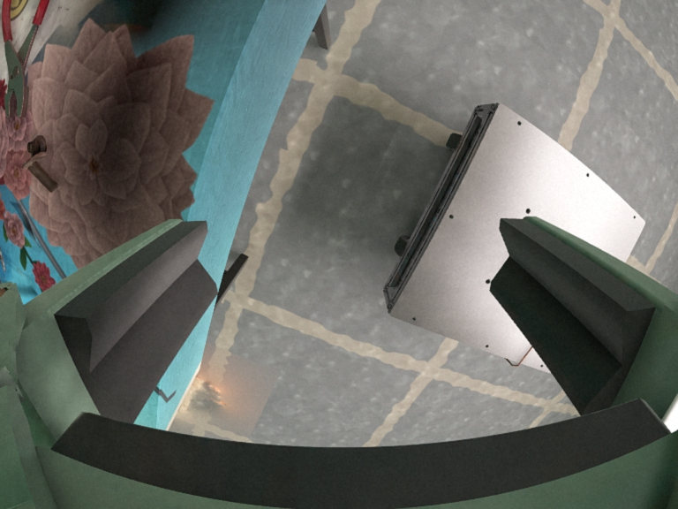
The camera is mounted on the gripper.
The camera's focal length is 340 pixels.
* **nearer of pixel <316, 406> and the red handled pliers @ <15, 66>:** red handled pliers @ <15, 66>
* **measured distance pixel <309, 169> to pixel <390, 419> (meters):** 1.116
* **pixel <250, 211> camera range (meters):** 1.059
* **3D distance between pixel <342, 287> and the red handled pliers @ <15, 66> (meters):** 1.063
